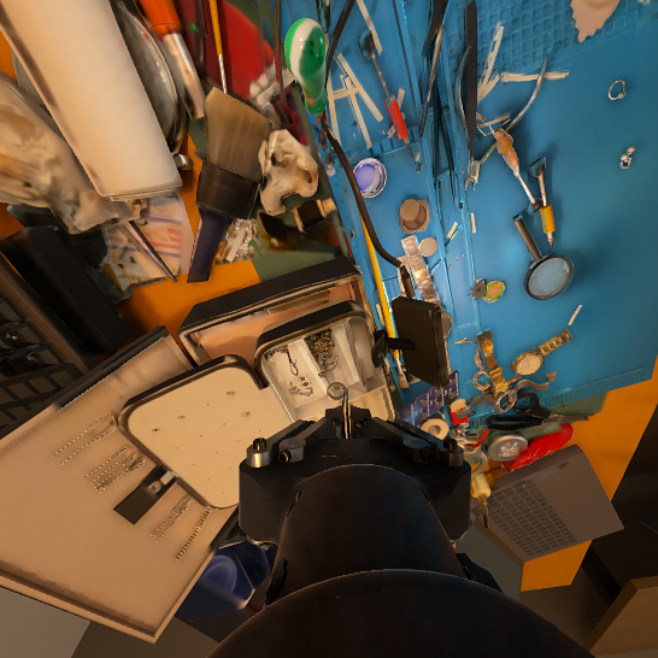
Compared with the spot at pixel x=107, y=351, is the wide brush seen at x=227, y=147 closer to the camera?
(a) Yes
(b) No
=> (a) Yes
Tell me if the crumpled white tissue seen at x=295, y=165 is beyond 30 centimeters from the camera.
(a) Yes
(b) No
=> (b) No
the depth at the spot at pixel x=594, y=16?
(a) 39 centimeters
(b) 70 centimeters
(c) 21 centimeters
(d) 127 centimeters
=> (c) 21 centimeters
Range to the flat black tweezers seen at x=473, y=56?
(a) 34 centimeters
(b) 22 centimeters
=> (b) 22 centimeters
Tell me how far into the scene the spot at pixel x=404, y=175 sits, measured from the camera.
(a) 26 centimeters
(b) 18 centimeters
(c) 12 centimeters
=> (a) 26 centimeters
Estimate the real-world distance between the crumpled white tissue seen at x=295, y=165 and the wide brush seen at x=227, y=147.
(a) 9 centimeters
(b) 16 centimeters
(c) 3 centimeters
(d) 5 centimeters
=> (d) 5 centimeters
